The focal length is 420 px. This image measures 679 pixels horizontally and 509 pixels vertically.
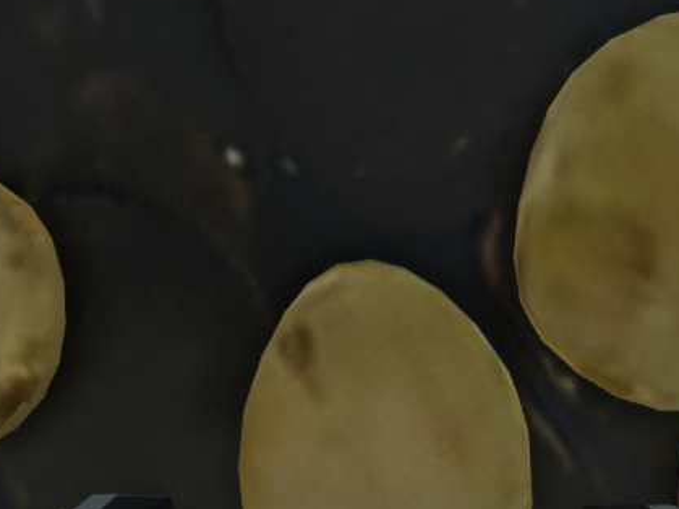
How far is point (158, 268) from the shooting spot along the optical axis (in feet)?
0.362

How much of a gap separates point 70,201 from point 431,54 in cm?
10.2

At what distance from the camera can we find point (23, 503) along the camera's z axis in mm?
110

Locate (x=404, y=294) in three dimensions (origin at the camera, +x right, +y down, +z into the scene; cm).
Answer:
(1.5, 0.9, 9.6)

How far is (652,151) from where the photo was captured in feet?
0.302

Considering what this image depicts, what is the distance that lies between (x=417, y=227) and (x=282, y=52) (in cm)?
5.7

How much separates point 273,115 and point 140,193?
0.134 ft

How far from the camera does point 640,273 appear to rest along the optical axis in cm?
9.2

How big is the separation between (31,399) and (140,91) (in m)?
0.083

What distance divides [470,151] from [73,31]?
111 mm

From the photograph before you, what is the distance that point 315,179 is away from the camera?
108 millimetres

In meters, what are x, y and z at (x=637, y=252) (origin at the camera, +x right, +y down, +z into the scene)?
(0.065, -0.001, 0.092)

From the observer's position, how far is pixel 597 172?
0.093 meters

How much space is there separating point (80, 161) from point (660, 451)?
16.3 cm

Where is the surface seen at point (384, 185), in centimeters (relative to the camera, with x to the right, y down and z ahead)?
(1.1, -1.7, 10.7)

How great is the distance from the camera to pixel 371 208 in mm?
107

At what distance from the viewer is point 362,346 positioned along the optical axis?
0.095 meters

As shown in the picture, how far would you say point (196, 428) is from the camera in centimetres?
10.8
